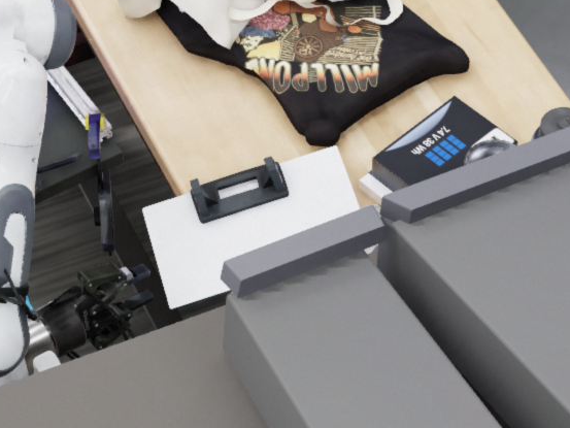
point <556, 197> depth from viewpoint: 2.13 meters.
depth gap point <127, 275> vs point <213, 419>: 1.16 meters.
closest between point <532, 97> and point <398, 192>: Point <398, 192>.
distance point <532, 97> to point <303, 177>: 0.39 meters.
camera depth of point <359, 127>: 3.53 meters.
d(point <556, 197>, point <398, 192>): 0.14 meters.
